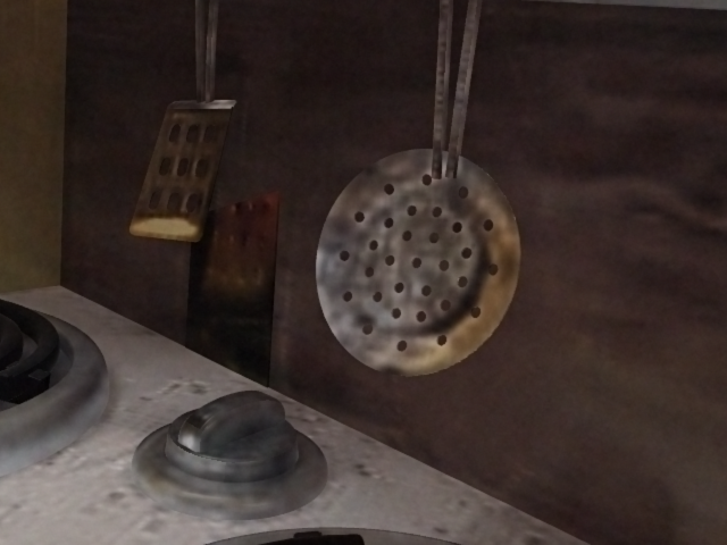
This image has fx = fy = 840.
**Question:** Which is the closer of the two, the skimmer ladle at (495,244) or point (13,429)?
**Answer:** skimmer ladle at (495,244)

**Question:** Depth of point (448,157) from the viewer (centimeters)?
**Answer:** 17.2

**Question:** How far is the stove knob at (256,422) from the slotted spatula at (185,186) (centimeters)?
**Answer:** 6.9

**Question:** point (56,232) vs the slotted spatula at (185,186), which is further away
**Answer:** point (56,232)

**Question:** how far past point (502,310) is the stove knob at (256,422), depth-wise
I need it in centimeters.
**Answer:** 7.2

